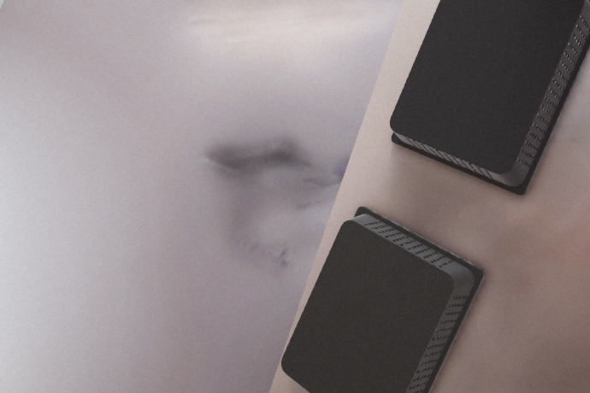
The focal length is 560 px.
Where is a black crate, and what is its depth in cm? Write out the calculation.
Pixel: (353, 317)
Opposite edges: (313, 288), (448, 352)
Apparent span = √((448 − 313)² + (352 − 288)²) = 149 px
Real span ≈ 29.2 cm
Distance from the camera = focal length × real span ÷ apparent span = 560 × 29.2 ÷ 149 = 109.7 cm
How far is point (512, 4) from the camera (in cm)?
102.8
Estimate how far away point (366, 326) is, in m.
1.079
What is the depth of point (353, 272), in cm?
110.8
